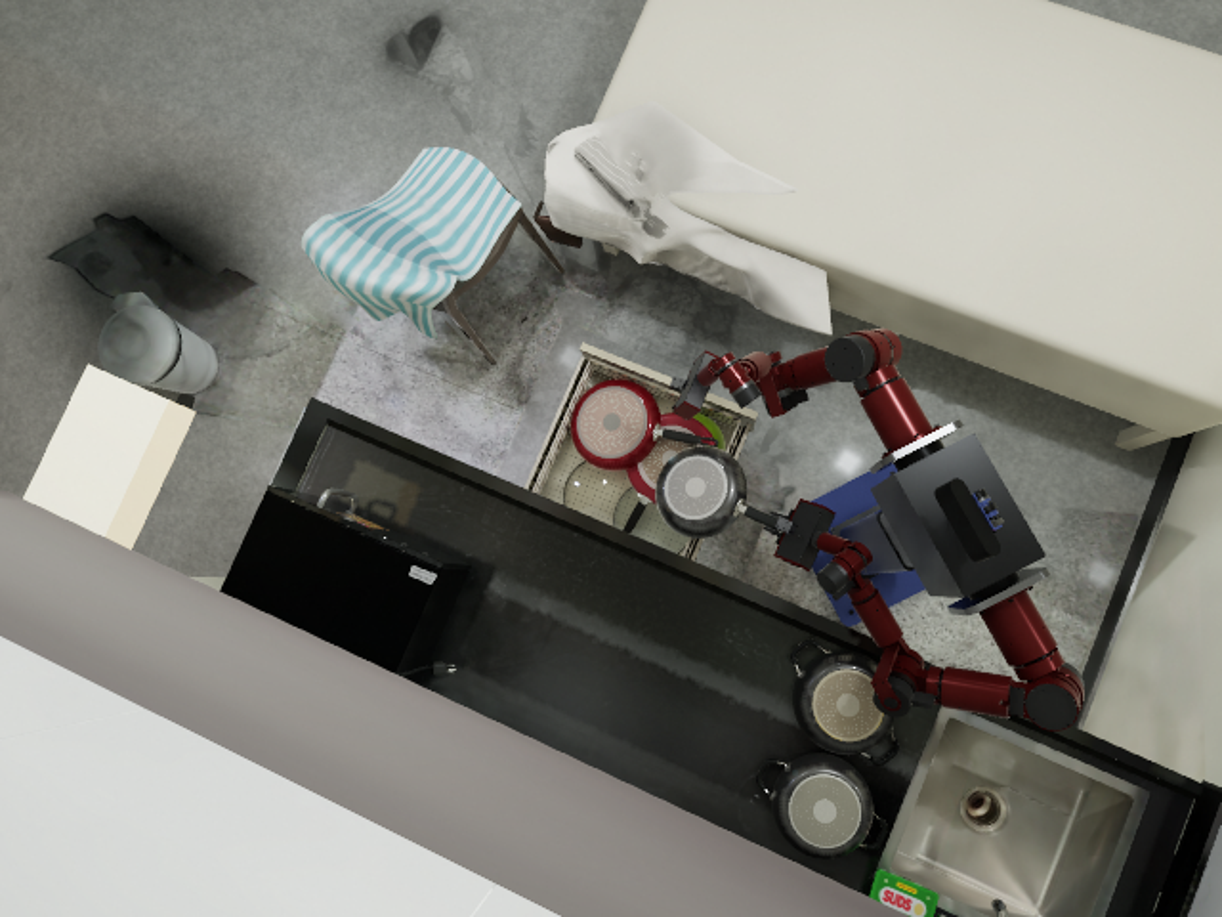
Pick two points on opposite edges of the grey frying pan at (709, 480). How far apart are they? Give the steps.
Real span: about 21.3 cm
Edge pixels: (713, 447), (720, 532)
Apparent span = sqrt((720 - 713)^2 + (532 - 447)^2) = 85 px
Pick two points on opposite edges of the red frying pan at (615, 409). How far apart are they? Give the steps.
Real span: about 21.7 cm
Edge pixels: (629, 380), (648, 454)
Apparent span = sqrt((648 - 629)^2 + (454 - 380)^2) = 76 px
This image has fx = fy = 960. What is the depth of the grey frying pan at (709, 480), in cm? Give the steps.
Depth = focal length * real span / apparent span = 960 * 21.3 / 85 = 240.6 cm
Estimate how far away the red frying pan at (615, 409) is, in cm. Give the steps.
Depth = focal length * real span / apparent span = 960 * 21.7 / 76 = 274.1 cm
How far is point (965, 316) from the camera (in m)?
2.550
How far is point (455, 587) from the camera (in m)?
2.326
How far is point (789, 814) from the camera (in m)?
2.169
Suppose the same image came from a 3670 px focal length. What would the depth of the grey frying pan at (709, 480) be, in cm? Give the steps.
Depth = focal length * real span / apparent span = 3670 * 21.3 / 85 = 919.7 cm
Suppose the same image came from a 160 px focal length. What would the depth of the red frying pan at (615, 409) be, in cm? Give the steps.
Depth = focal length * real span / apparent span = 160 * 21.7 / 76 = 45.7 cm
